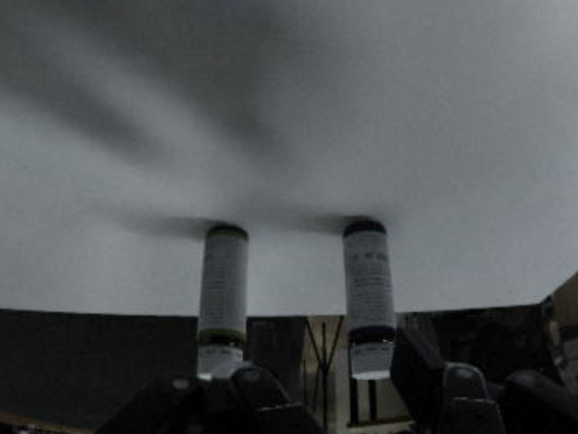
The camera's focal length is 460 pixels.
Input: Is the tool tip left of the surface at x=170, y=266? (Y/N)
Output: N
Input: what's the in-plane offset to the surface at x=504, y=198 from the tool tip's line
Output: 9.7cm to the right; 5.1cm up
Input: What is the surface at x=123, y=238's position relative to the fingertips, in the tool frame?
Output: 10.6cm to the left; 2.2cm up; 9.9cm forward
